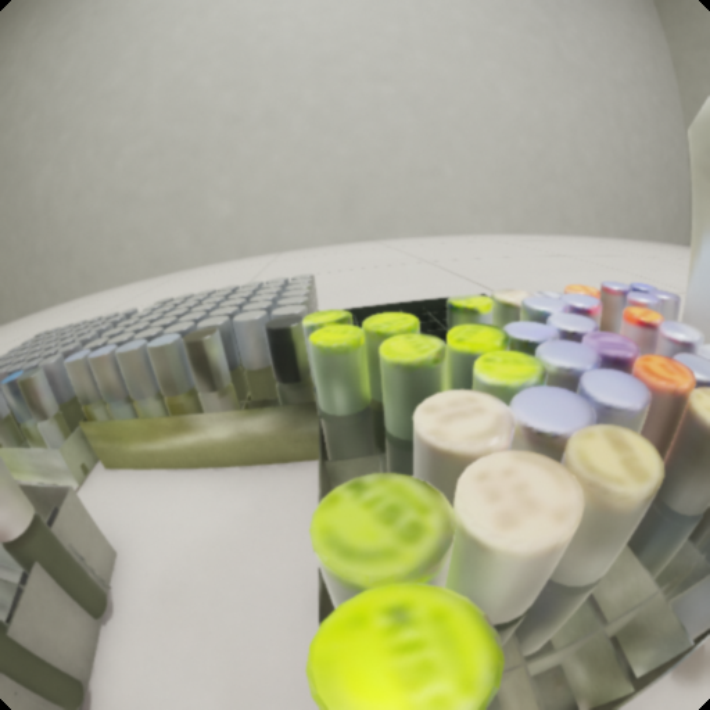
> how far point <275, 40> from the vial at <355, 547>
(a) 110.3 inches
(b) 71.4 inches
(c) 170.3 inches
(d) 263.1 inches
b
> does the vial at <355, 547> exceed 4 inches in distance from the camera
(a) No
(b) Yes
a
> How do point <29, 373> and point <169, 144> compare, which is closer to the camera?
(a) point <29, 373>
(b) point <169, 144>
a
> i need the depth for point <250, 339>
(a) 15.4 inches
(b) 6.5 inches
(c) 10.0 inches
b
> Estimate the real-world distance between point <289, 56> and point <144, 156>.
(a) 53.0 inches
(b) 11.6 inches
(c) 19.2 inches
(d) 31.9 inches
d
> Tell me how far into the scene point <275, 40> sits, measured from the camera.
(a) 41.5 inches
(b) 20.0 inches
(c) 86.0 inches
a
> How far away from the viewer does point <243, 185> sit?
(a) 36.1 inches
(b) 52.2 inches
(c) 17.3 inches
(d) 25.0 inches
b
